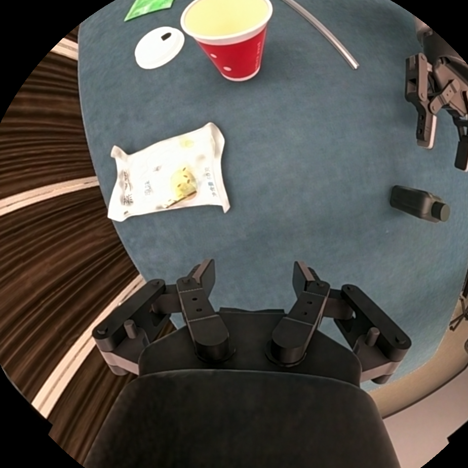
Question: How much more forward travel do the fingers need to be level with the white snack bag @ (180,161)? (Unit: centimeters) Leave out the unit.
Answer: 7.0

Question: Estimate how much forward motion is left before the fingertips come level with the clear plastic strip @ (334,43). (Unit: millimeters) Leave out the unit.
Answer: 72

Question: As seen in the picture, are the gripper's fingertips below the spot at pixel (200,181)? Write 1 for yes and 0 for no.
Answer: 1

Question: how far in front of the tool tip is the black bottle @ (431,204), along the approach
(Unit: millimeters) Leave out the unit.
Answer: 21

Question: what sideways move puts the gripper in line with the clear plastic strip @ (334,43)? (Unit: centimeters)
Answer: right: 10.8

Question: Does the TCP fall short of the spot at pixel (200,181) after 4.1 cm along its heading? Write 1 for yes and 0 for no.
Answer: 1

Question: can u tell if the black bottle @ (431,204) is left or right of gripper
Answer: right

